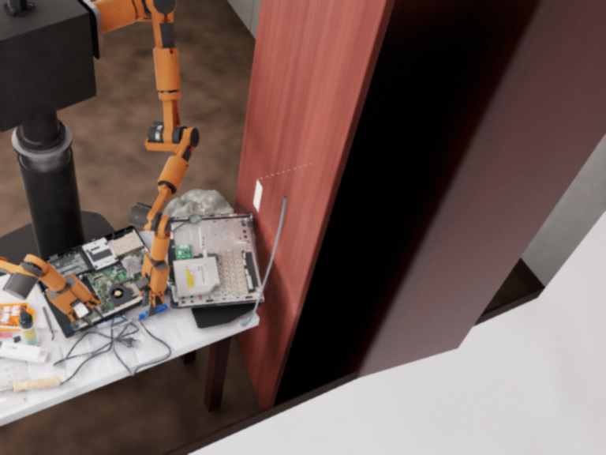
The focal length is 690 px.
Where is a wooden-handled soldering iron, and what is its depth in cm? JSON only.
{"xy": [43, 381], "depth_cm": 183.8}
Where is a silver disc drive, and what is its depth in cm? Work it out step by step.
Pixel: (191, 283)
Endpoints: (174, 279), (218, 274)
Span in pixels = √((218 - 174)² + (279 - 274)²) = 44 px
Real span ≈ 13.0 cm
Depth = focal length × real span / span in pixels = 690 × 13.0 / 44 = 203.9 cm
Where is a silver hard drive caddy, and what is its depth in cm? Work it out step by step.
Pixel: (107, 258)
Endpoints: (89, 260), (111, 248)
Span in pixels = √((111 - 89)² + (260 - 248)²) = 25 px
Real span ≈ 7.5 cm
Depth = focal length × real span / span in pixels = 690 × 7.5 / 25 = 207.0 cm
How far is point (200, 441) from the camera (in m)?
2.504
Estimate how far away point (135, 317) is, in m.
2.030
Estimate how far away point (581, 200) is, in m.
2.866
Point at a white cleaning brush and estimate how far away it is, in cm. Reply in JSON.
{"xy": [9, 351], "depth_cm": 186.5}
